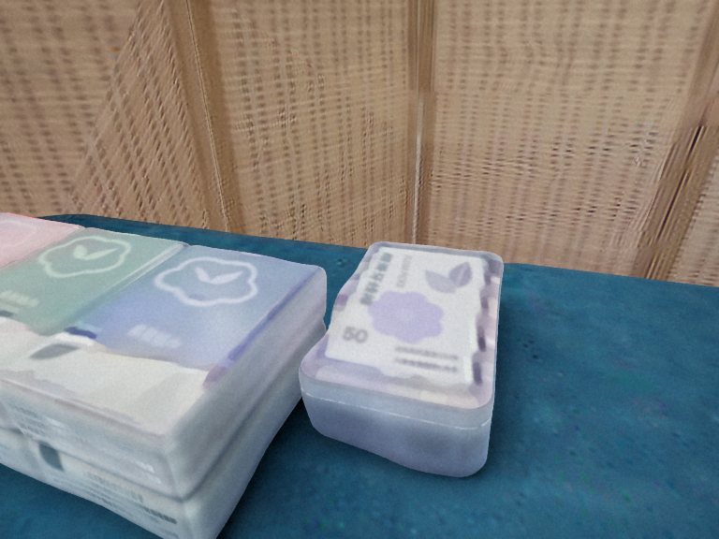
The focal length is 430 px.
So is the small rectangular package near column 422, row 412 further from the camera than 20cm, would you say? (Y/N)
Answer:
N
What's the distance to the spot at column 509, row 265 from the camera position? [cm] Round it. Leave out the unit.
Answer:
23
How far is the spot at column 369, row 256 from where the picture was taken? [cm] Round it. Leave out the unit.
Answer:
18
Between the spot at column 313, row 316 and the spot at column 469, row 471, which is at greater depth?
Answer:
spot at column 313, row 316
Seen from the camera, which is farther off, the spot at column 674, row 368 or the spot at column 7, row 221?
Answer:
spot at column 7, row 221
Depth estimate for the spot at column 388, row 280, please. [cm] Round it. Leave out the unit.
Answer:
17
